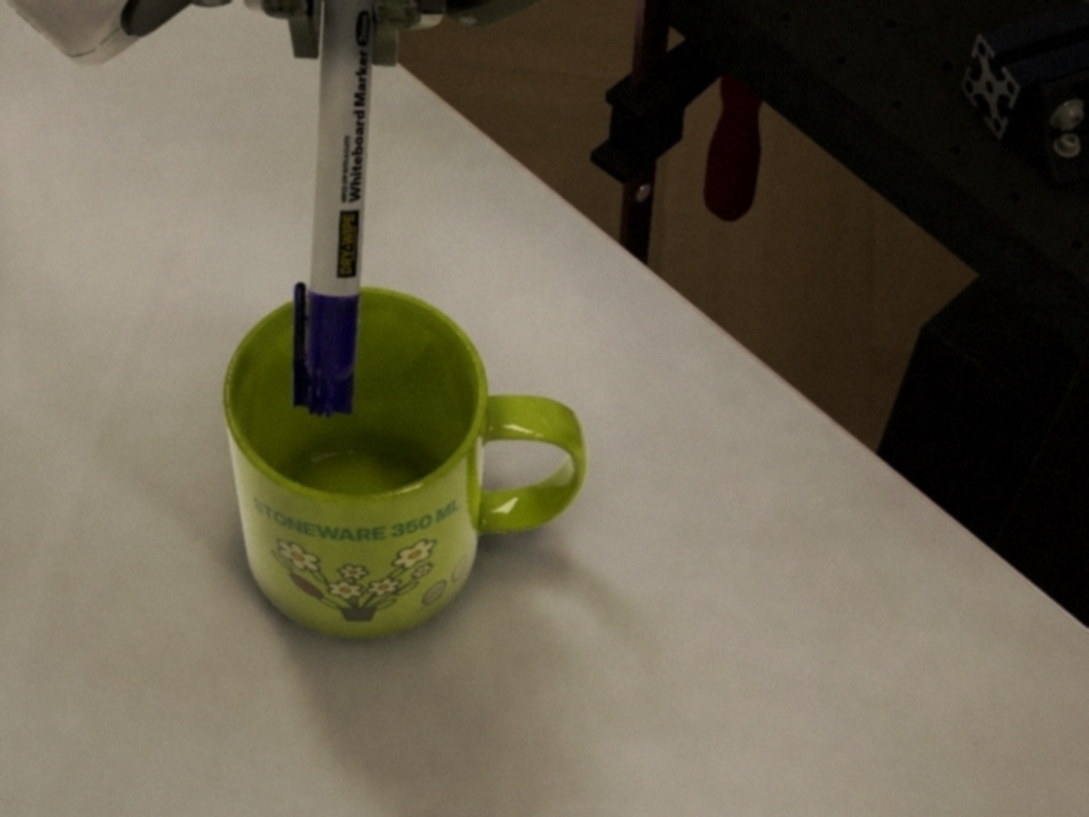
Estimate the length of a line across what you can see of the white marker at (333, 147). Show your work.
Actual span ≈ 1.5 cm
Edge pixels: (316, 146), (366, 149)
Span in pixels = √((366 - 316)² + (149 - 146)²) = 50 px
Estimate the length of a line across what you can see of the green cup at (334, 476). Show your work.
Actual span ≈ 10.7 cm
Edge pixels: (246, 547), (481, 360)
Span in pixels = √((481 - 246)² + (547 - 360)²) = 300 px
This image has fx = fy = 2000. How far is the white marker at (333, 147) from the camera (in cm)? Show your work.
Distance = focal length · actual span / span in pixels = 2000 · 1.5 / 50 = 60.0 cm
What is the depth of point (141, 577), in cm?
71.7
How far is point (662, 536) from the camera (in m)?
0.738
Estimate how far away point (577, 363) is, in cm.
77.9
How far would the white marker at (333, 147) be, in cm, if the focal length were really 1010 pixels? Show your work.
Distance = focal length · actual span / span in pixels = 1010 · 1.5 / 50 = 30.3 cm
